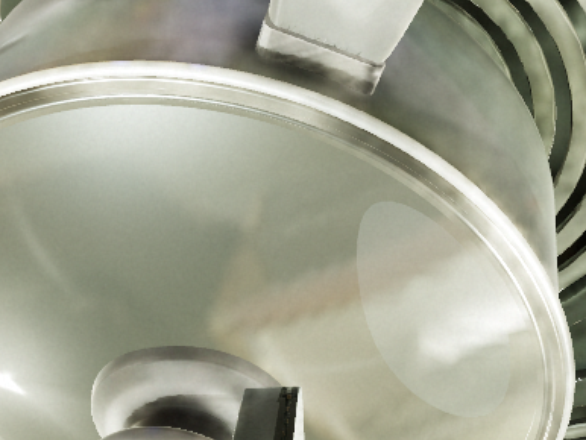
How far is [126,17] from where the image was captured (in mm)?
295

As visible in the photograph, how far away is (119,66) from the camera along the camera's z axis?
26.9 centimetres

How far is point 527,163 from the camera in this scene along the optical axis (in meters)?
0.325

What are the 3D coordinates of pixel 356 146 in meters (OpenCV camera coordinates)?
(0.014, -0.017, 0.271)

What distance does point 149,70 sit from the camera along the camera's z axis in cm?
26.7

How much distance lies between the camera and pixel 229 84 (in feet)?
0.872

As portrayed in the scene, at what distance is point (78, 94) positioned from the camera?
0.274 metres

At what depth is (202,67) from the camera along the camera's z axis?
26.6 centimetres

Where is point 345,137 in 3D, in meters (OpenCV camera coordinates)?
(0.012, -0.019, 0.270)

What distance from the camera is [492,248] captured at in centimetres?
28.3
